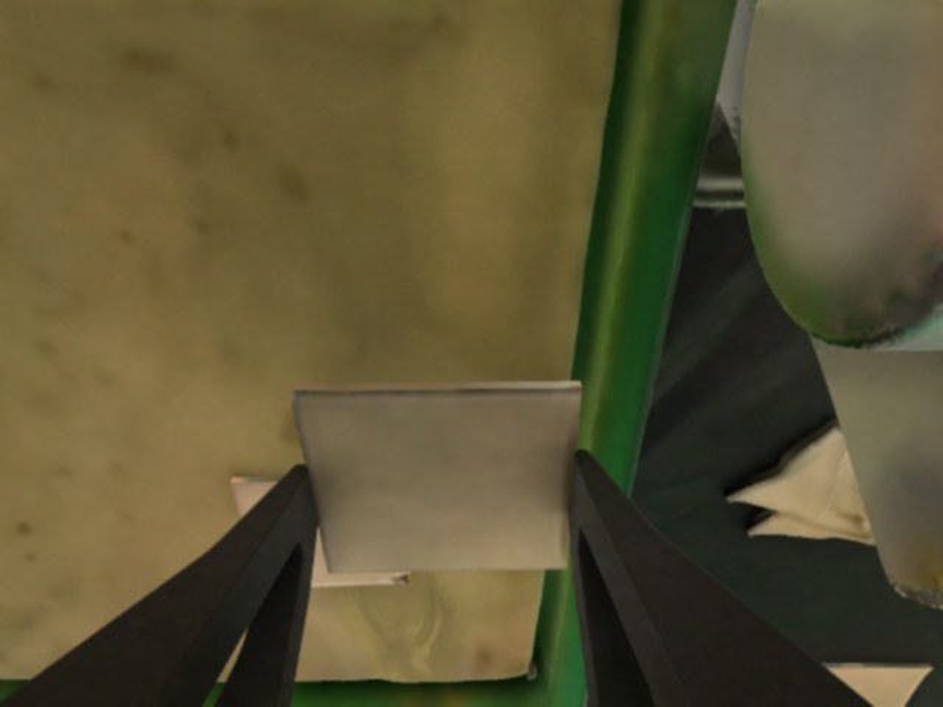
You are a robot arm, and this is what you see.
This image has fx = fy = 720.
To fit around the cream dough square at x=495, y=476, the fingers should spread 5.1 centimetres.
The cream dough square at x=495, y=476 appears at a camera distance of 13.9 centimetres.
